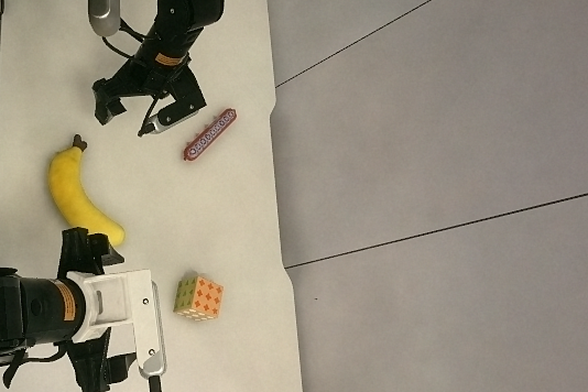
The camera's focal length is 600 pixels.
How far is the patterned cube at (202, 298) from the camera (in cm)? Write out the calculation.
True size ≈ 7.6 cm
Opposite edges: (176, 294), (219, 302)
Size in pixels = √((219 - 176)² + (302 - 294)²) = 44 px
Distance = focal length · true size / size in pixels = 600 · 7.6 / 44 = 103.6 cm
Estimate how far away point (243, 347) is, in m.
1.097
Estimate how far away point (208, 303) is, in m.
1.002
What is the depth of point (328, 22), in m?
1.237
